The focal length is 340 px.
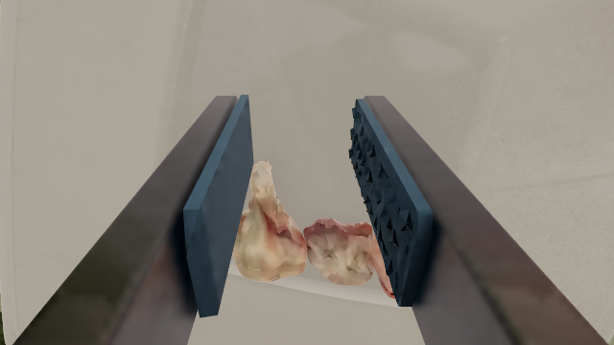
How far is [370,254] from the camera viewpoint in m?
0.14

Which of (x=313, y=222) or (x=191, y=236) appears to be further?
(x=313, y=222)

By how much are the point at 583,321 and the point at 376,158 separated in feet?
0.13

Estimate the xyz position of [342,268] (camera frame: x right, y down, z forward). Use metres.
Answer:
(0.016, 0.042, 0.146)

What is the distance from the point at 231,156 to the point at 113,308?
1.49 inches

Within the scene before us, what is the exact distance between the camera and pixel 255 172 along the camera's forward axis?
0.13 m

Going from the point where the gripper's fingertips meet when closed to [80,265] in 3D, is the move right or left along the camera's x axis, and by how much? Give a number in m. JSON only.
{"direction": "left", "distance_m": 0.021}

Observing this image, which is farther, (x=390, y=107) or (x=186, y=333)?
(x=390, y=107)

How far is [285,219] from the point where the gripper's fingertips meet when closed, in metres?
0.06

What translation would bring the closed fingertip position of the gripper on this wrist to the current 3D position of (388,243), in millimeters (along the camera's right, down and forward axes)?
(16, 24, -36)

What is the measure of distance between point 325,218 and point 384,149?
92 mm

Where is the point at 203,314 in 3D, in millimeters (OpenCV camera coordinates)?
(-15, 21, 50)

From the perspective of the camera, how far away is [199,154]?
0.06 metres

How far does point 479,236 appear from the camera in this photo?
3.9 centimetres

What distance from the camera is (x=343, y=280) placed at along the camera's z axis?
0.15m

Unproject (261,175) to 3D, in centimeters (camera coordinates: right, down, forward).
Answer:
(-1.8, 0.1, 13.1)

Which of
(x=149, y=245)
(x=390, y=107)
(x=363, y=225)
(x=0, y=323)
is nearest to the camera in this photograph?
(x=149, y=245)

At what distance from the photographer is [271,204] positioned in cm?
13.4

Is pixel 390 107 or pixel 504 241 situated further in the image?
pixel 390 107

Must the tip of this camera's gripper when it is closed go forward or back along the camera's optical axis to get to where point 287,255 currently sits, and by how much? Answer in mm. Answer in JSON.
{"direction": "forward", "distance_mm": 45}

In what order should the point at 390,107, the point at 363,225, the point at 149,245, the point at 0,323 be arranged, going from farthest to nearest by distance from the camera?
the point at 0,323 → the point at 363,225 → the point at 390,107 → the point at 149,245

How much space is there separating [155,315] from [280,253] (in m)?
0.10

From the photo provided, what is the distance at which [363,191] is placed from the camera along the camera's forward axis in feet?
0.25

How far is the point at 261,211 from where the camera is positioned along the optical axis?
0.440 ft

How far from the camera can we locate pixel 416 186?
0.05 metres

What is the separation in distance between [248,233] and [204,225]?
0.09 meters
